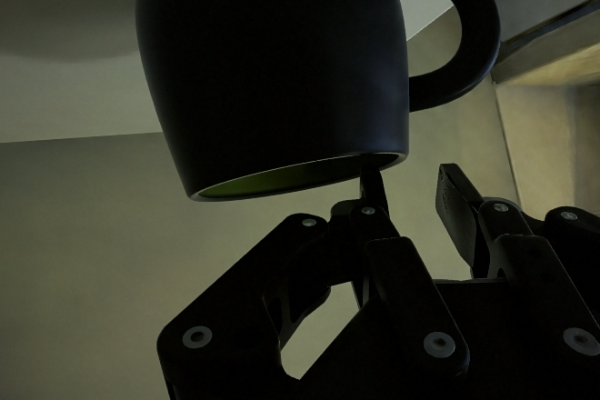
From the wrist camera view, how far is the spot at pixel <34, 102> from the fingertips, in cm? Leave out the unit. 29.2
The spot at pixel <127, 35> closer than 30 cm to the fingertips? Yes.
how far left or right do the fingers have to go to be in line with the spot at pixel <52, 35>
(in cm) left: 18.2
if the hand moves 3.6 cm straight ahead, does it still fall short of the spot at pixel <52, 35> Yes.
by how far is the spot at pixel <52, 35> above or below the gripper axis in the wrist cam image
(in cm) up: 5.2
